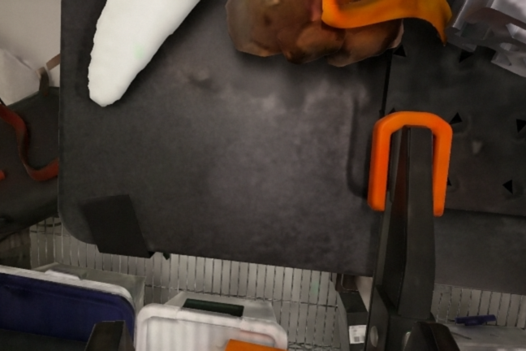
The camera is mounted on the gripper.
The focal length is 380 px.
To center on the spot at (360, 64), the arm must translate right.
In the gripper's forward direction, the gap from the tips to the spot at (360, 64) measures 4 in.
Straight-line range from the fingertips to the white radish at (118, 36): 5 in.
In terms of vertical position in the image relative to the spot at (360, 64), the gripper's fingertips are further down.
